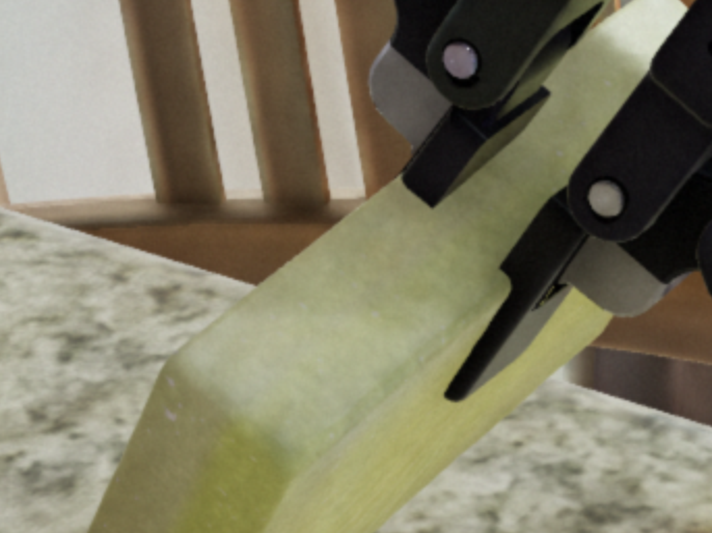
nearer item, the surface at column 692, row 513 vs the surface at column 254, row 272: The surface at column 692, row 513
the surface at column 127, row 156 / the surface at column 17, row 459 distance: 85.9 cm
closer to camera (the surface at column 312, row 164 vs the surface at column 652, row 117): The surface at column 652, row 117
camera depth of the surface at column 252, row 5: 115.9 cm
